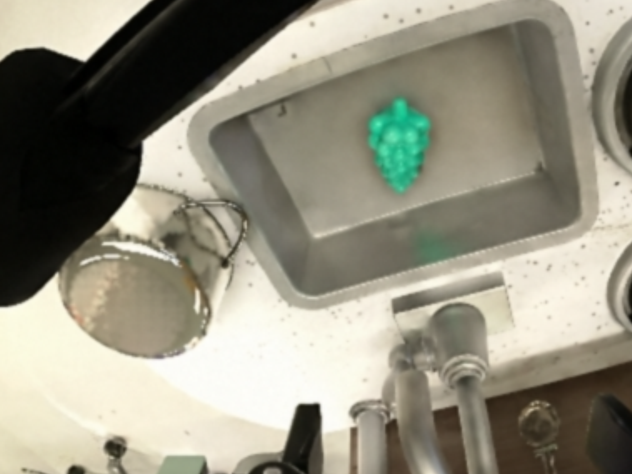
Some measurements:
The green toy located at (392, 144) sideways from the fingers: how far in centimetres? Answer in JSON. Positive means right. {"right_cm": -1.1}
If I want the jaws centered on the tap spout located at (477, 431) vertically in the wrist view, how far up or down do I go in centimetres? Answer in JSON. Count down as positive. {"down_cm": 8.8}
I need to point straight at the hanging utensil located at (534, 416). How much left/right, how much up/down in centimetres? Answer in JSON. Use signs: + is right and down. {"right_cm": 11.3, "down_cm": 11.9}
Which one is the hand closer to, the surface at (581, 124) or the surface at (316, 381)? Answer in JSON. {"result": "surface at (581, 124)"}
Determine whether the silver pot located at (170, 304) is within 14 centimeters of the end-effector fingertips. Answer in JSON. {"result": false}
